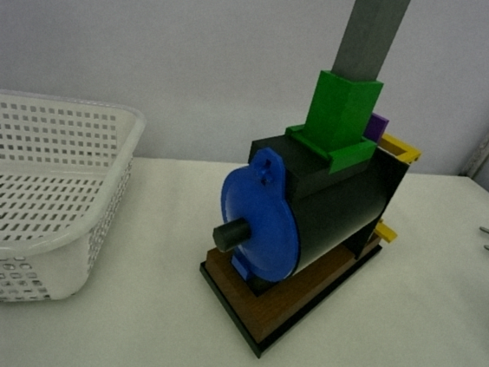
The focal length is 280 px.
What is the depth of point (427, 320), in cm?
34.4
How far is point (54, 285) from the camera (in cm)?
24.5
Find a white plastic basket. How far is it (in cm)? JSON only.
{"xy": [60, 259], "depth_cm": 22.8}
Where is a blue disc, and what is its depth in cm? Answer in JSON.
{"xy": [257, 225], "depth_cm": 22.0}
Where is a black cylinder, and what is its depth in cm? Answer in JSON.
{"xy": [333, 242], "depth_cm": 24.4}
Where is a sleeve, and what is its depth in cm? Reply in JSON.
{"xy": [331, 100], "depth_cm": 21.5}
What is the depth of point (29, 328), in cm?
24.6
